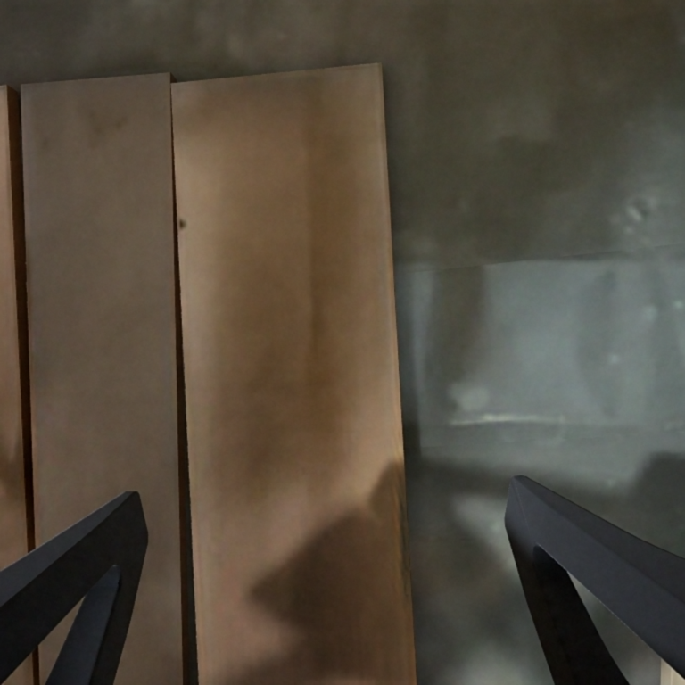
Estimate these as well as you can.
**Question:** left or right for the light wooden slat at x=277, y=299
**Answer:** left

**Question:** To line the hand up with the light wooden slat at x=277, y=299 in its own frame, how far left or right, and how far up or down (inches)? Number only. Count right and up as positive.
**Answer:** [-0.6, 1.0]

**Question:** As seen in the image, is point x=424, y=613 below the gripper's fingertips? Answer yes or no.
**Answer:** Yes

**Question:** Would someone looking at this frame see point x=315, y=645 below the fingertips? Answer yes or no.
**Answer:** Yes

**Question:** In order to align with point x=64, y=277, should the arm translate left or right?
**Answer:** left

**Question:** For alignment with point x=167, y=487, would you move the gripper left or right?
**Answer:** left

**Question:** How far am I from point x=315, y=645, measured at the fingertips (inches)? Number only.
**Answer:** 2.9

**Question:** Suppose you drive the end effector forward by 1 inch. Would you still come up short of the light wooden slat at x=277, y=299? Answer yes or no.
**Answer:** Yes

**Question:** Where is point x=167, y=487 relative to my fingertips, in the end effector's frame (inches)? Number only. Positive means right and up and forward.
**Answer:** [-2.0, -1.2, 1.7]

